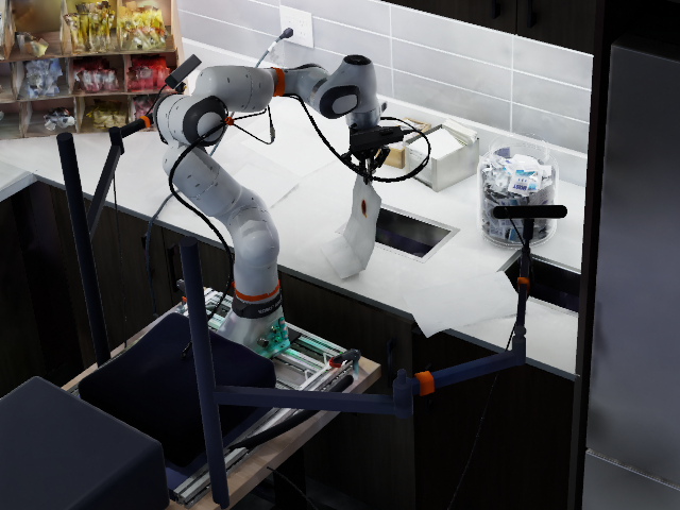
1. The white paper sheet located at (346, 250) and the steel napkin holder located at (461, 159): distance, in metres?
It's about 0.48 metres.
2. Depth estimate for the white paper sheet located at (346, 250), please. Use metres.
It's about 3.98 metres away.
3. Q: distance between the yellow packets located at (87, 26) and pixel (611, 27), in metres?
approx 1.90 metres
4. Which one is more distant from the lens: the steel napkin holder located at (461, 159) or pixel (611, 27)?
The steel napkin holder located at (461, 159), by depth.
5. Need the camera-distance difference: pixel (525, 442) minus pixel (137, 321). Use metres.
Close to -0.74 metres.
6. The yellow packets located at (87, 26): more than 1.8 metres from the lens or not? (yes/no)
yes
